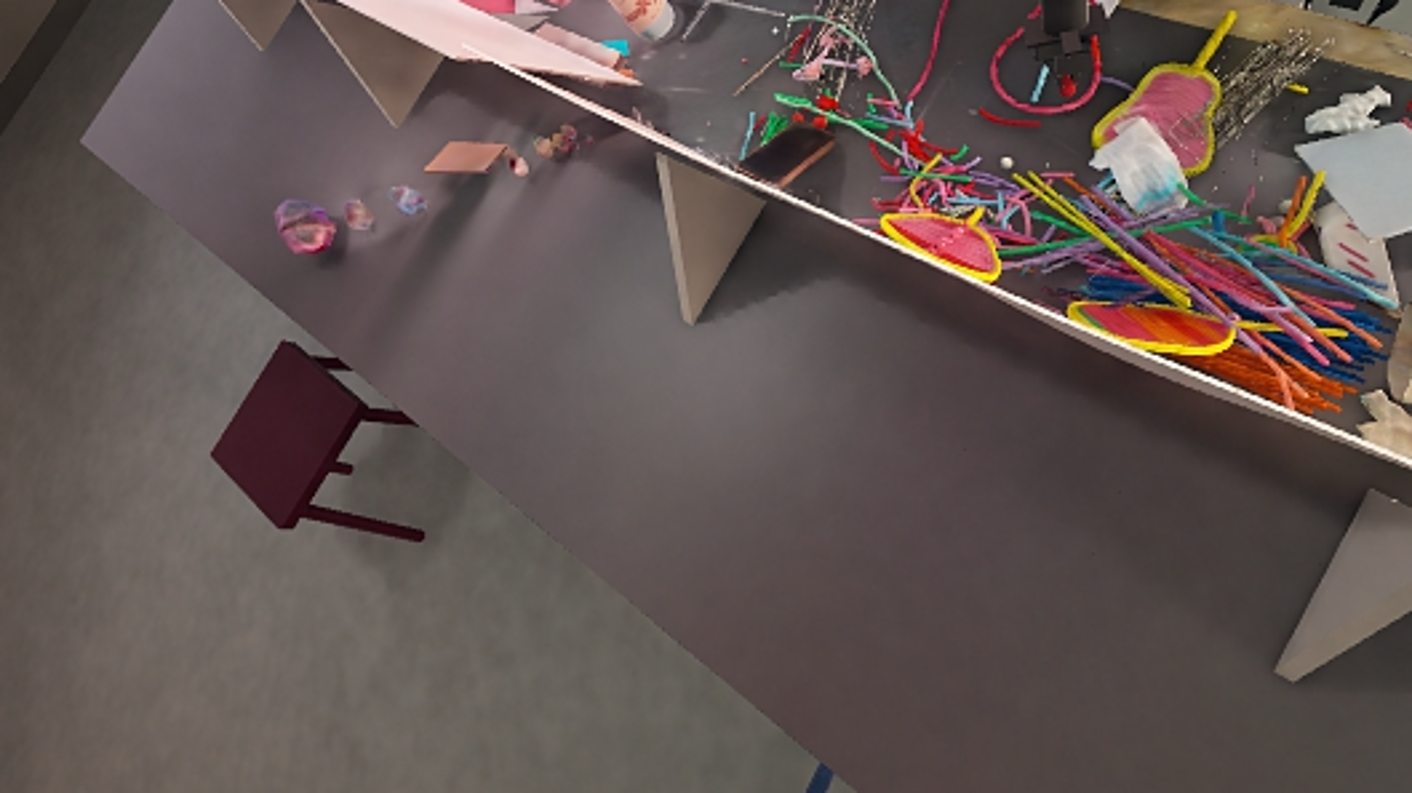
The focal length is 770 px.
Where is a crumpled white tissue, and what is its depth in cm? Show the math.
Position in the image: (1149, 166)
Opposite edges: (1121, 194), (1168, 147)
Apparent span = sqrt((1168 - 1121)^2 + (194 - 147)^2) = 66 px
Physical span: about 8.9 cm
Distance from the camera = focal length * physical span / apparent span = 770 * 8.9 / 66 = 103.8 cm
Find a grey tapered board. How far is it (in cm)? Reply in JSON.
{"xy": [1394, 583], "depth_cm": 71.7}
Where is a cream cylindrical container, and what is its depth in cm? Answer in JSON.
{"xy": [652, 12], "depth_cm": 139.6}
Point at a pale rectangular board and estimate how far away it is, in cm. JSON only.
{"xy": [1381, 182], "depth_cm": 92.6}
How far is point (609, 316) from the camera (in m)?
1.329
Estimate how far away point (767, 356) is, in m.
1.208
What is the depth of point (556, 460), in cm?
128.9
